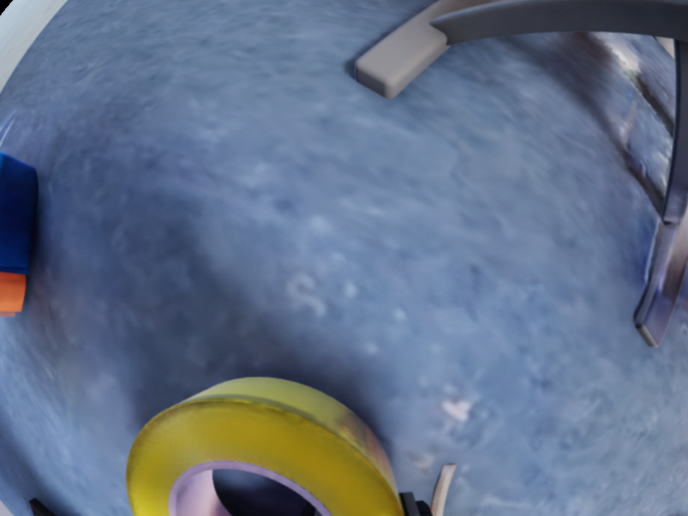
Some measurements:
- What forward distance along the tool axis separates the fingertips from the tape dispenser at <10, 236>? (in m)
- Still 0.012 m.
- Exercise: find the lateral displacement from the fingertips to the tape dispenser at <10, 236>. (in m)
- 0.305 m to the left, more or less.
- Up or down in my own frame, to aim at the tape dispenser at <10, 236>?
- Up, in its own frame.
